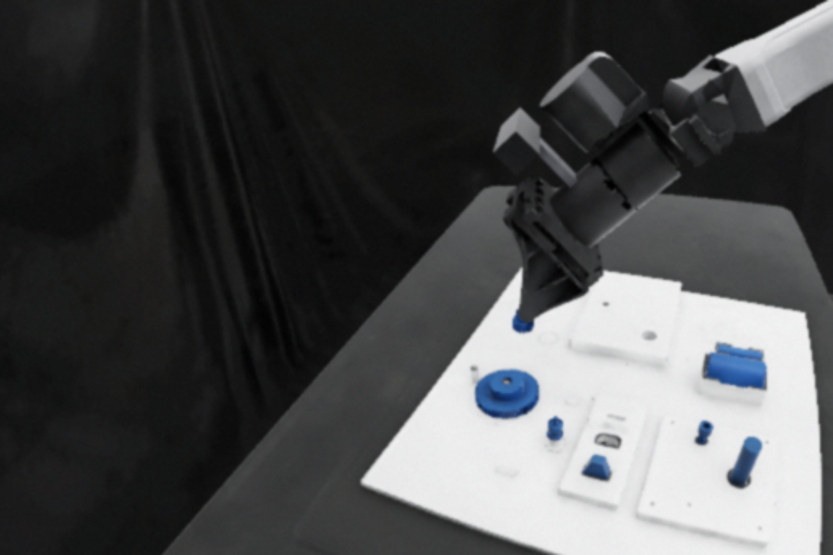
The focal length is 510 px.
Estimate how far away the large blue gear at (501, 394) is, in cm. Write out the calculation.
Physical size ≈ 5.9 cm
Edge pixels: (475, 397), (538, 391)
Size in the image = √((538 - 475)² + (397 - 391)²) = 63 px
Distance = focal length · physical size / size in the image = 510 · 5.9 / 63 = 47.8 cm
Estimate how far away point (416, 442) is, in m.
0.451
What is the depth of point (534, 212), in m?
0.382
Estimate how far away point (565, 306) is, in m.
0.578
